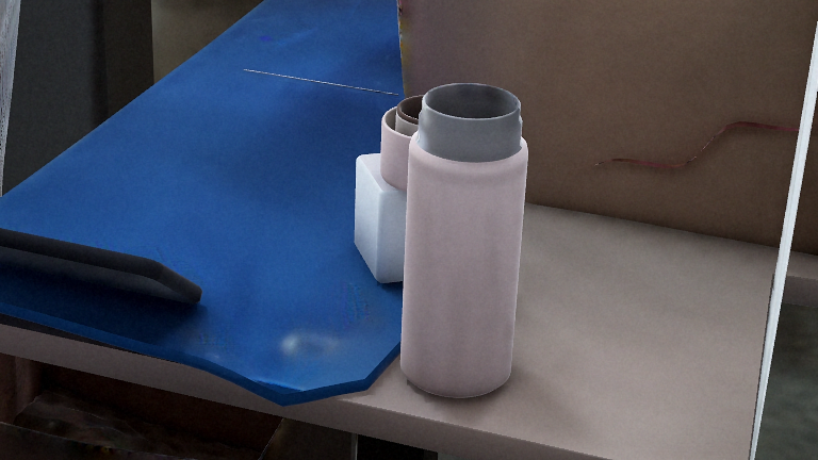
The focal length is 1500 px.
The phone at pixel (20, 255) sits 33 in from the camera.
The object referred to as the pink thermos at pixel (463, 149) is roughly 7 in long.
